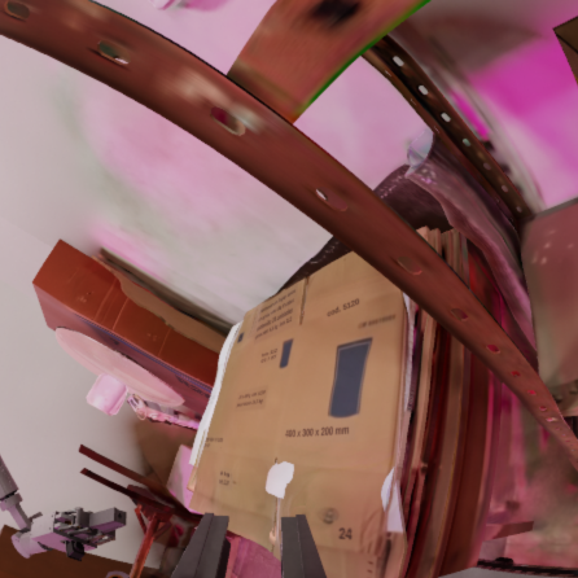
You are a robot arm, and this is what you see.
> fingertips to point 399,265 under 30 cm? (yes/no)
yes
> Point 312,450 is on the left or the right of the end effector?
Right, judging by the image.
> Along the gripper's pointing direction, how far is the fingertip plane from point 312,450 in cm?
Estimated 27.7 cm.
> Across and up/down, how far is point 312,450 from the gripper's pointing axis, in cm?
It's 6.2 cm to the right and 6.5 cm down.
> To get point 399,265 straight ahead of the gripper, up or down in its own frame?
In gripper coordinates, the vertical direction toward point 399,265 is up.
